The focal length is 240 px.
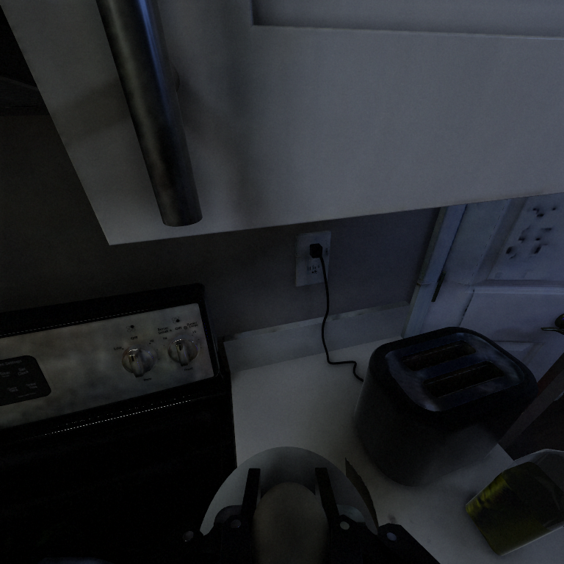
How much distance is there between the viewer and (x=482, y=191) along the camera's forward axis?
0.130 m

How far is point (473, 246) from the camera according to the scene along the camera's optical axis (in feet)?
1.943

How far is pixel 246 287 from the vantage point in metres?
0.524

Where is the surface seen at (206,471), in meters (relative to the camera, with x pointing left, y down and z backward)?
(0.134, 0.338, -0.432)

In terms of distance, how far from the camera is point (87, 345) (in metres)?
0.377

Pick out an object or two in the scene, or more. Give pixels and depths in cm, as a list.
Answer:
- olive oil bottle [530,504]: 28.0 cm
- black toaster [416,432]: 32.9 cm

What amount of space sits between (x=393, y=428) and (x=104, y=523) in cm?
47.2

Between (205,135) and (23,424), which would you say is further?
(23,424)

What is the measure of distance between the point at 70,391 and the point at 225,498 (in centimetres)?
39.0

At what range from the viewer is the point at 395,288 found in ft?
2.083

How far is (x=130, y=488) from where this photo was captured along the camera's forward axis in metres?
0.415

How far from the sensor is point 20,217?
14.30 inches

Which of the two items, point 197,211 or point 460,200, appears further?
point 460,200

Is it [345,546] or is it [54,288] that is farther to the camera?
[54,288]

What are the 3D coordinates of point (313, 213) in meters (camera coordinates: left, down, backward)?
(-0.015, -0.032, -0.114)

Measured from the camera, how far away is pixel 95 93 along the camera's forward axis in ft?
0.248

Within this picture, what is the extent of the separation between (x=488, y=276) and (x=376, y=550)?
0.746m

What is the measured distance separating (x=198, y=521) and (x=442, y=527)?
1.218ft
